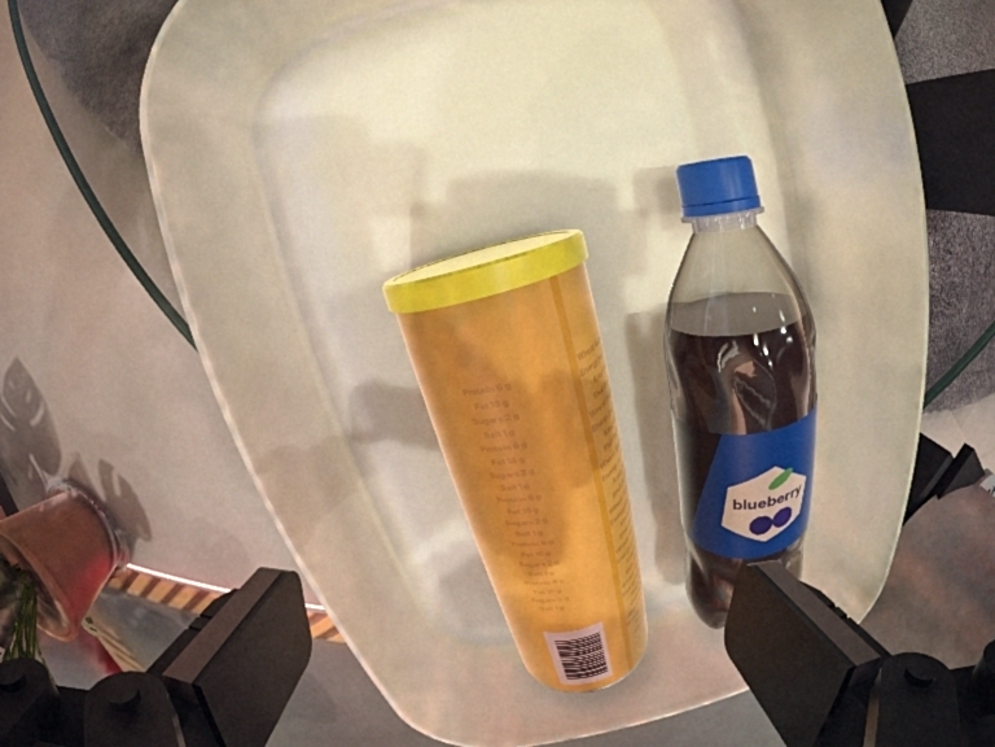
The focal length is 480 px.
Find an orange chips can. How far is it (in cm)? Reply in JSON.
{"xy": [511, 428], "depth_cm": 14.7}
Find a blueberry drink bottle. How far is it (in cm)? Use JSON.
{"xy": [748, 468], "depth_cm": 16.3}
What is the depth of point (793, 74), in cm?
15.2
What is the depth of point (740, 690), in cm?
19.2
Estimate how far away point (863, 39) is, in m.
0.11
